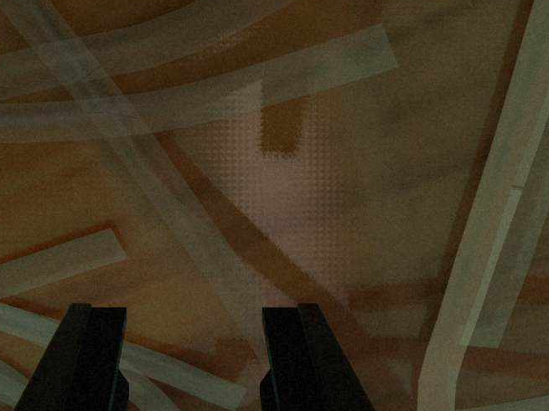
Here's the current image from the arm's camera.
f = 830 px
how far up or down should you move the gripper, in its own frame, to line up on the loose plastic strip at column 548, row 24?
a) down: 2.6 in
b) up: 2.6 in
b) up: 2.6 in
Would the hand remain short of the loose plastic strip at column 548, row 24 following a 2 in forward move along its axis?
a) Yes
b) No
b) No
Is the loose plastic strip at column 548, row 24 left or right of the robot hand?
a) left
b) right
b) right
